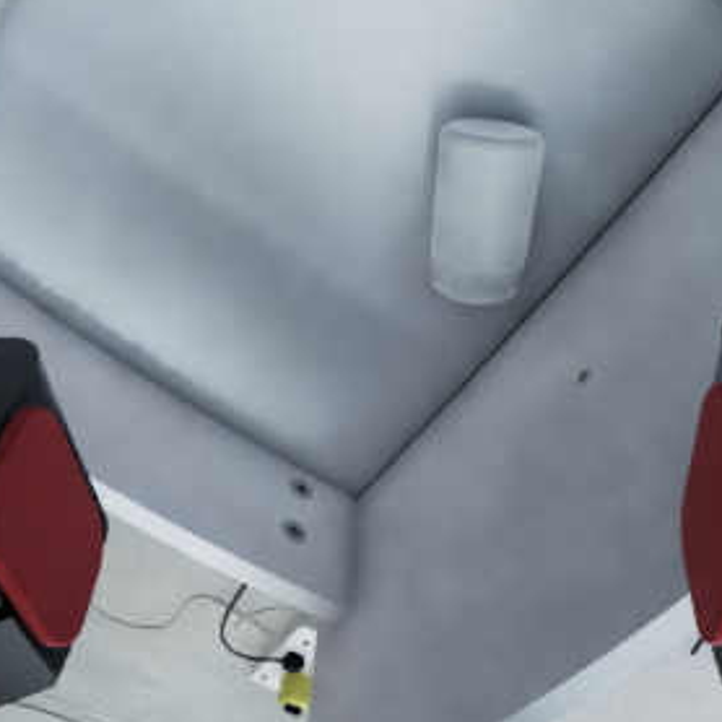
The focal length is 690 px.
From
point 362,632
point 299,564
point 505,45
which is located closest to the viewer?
point 505,45

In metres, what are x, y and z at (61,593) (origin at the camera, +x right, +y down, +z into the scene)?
(-0.047, 0.037, 0.097)

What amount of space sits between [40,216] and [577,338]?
25.3cm

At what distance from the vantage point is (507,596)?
8.53 inches

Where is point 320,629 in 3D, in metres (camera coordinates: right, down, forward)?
(-0.022, 0.135, 0.328)

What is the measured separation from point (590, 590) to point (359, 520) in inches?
7.49

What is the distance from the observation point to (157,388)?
1.138ft

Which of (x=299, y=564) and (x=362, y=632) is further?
(x=299, y=564)

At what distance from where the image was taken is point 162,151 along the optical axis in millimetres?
285

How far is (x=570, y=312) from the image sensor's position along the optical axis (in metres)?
0.281

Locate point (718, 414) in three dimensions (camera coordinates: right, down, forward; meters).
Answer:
(0.048, 0.008, 0.084)

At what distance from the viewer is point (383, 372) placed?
336 millimetres

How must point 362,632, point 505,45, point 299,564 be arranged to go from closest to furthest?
point 505,45 → point 362,632 → point 299,564

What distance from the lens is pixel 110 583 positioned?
936mm

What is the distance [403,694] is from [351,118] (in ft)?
0.749

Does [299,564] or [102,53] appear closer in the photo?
[102,53]

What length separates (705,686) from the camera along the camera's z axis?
3.401ft

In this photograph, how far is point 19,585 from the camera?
0.281ft

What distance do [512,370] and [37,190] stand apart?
0.238 metres

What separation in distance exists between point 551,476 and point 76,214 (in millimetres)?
239

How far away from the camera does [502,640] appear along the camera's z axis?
20.6cm

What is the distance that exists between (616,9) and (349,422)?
0.770 feet
